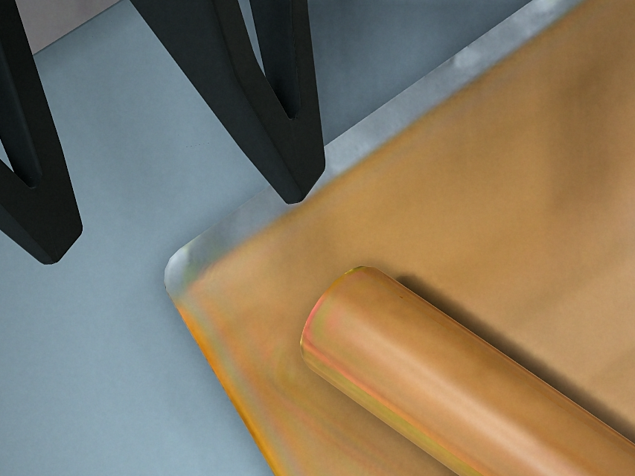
Tell me how far into the scene the wooden rolling pin located at <428, 389> sits, measured from the camera. Round it. Maybe 62 cm.
Can you tell how far pixel <633, 462> is from the camera? Round it. It's about 61 cm away.
Estimate the distance between the camera and pixel <290, 376>. Round it. 66 cm from the camera.
What's the z-distance of pixel <500, 144> from the camera? Round it. Somewhere near 66 cm.
